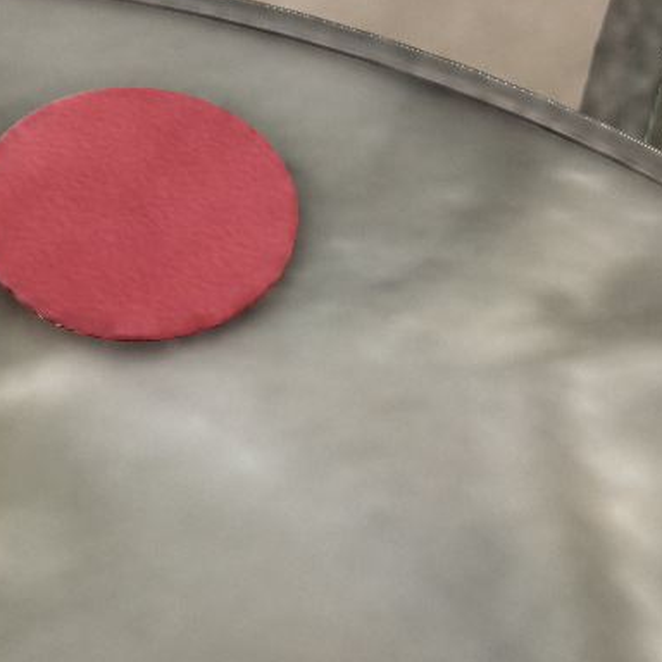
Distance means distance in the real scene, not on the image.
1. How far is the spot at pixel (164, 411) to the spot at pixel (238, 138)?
around 0.092 m
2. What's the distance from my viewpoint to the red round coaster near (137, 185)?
around 0.526 m
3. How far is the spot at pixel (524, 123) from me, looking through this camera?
around 0.570 m
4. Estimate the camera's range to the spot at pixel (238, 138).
around 0.542 m
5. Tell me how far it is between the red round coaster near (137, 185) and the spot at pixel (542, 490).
around 0.137 m
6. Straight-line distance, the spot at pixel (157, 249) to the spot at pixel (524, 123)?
around 0.124 m
